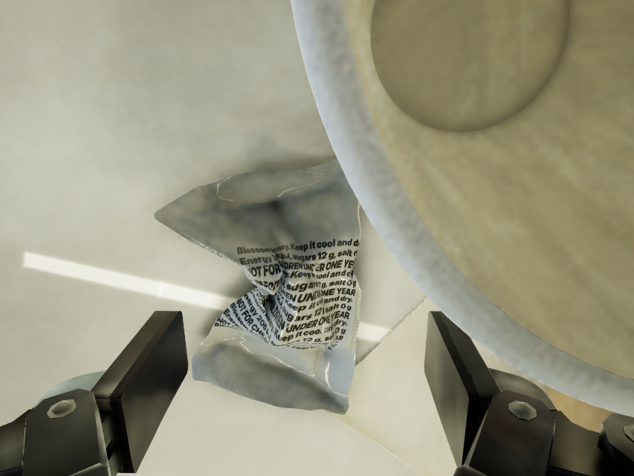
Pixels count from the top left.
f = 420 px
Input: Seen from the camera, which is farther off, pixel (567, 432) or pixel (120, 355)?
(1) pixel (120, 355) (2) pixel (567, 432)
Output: (1) pixel (120, 355)
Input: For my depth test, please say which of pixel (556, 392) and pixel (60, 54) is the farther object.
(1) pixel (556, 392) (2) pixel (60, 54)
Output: (1) pixel (556, 392)
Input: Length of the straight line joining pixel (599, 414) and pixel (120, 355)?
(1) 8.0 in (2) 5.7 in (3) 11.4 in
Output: (2) 5.7 in
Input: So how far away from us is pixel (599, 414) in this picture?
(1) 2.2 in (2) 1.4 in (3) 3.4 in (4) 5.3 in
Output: (4) 5.3 in
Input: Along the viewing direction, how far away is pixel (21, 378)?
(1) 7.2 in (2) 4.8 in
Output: (1) 7.2 in
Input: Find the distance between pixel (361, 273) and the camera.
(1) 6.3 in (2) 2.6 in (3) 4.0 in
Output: (1) 6.3 in
